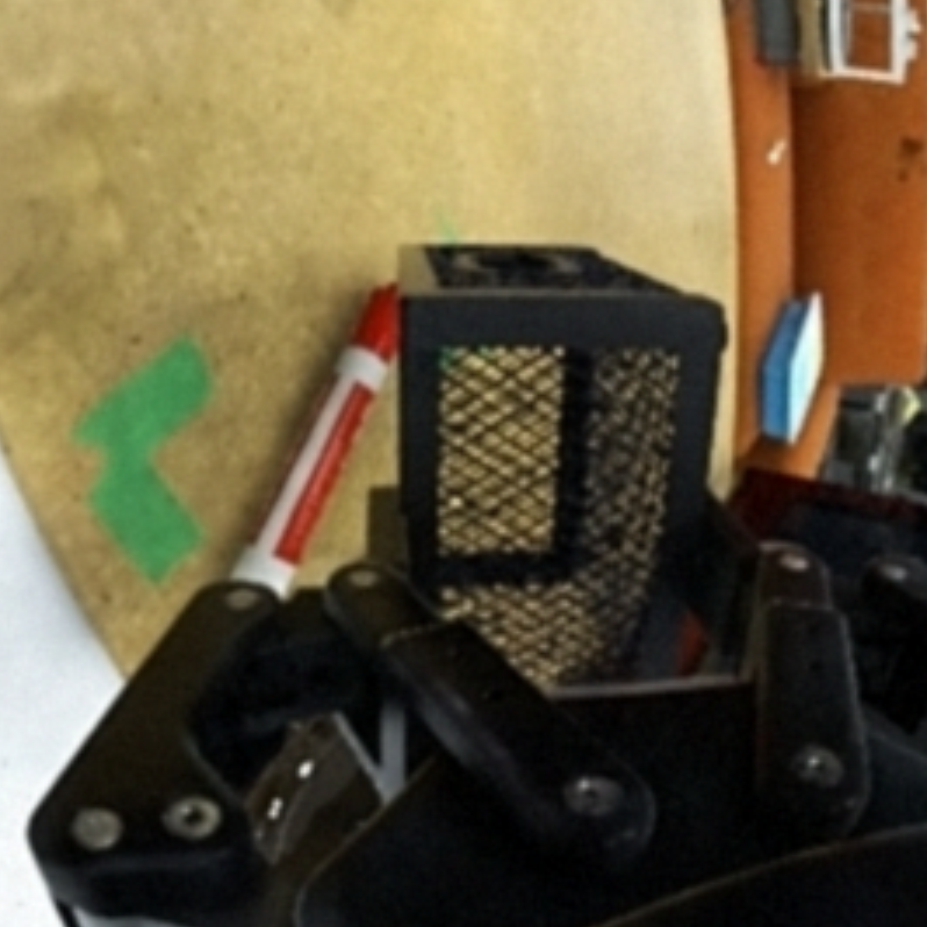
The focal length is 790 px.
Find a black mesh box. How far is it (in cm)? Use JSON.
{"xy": [663, 318], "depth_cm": 13.5}
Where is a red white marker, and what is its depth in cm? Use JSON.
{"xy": [357, 381], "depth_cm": 26.1}
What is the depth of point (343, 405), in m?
0.259
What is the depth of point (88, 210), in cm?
19.3
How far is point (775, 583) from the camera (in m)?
0.113
